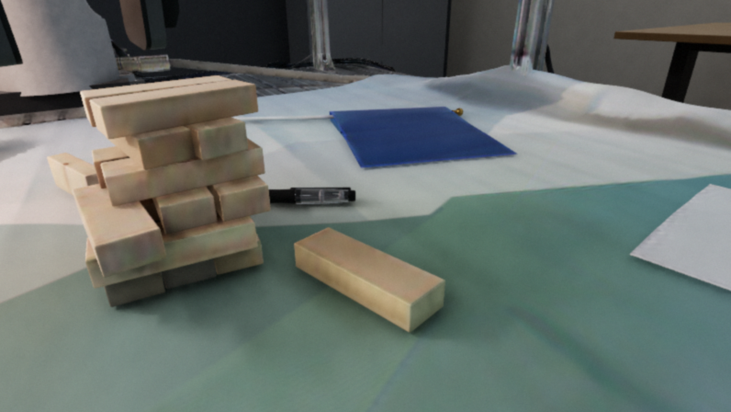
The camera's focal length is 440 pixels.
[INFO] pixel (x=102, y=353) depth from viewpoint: 6.8 in
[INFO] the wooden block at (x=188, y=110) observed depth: 8.1 in
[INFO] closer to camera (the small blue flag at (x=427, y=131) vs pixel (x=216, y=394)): pixel (x=216, y=394)
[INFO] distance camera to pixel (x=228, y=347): 6.9 in
